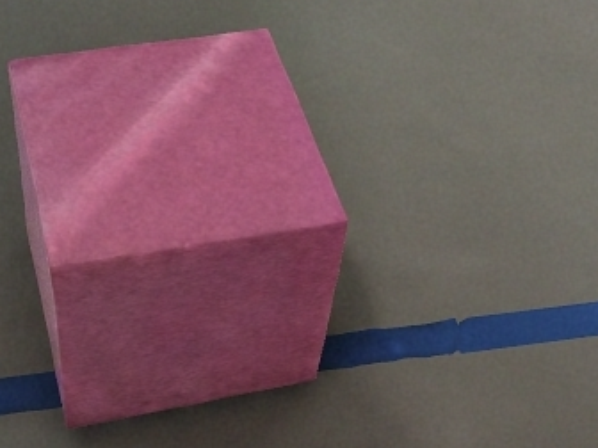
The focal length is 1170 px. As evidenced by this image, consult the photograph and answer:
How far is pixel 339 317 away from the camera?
29.1 centimetres

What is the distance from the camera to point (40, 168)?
0.234m

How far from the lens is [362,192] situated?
318 mm

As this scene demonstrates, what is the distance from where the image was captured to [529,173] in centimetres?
32.8

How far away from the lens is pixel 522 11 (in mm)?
372

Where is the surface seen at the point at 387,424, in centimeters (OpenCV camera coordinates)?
(2.0, 4.6, 27.4)

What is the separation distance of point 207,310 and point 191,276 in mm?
13

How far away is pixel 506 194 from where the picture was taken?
1.056 feet

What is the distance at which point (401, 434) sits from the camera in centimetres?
27.2

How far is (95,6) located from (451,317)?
0.485ft

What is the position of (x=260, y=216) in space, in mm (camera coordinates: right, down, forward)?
(-8, -2, 232)

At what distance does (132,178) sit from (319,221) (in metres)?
0.038

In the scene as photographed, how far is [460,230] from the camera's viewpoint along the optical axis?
1.025 feet

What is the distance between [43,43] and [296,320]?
0.450 ft
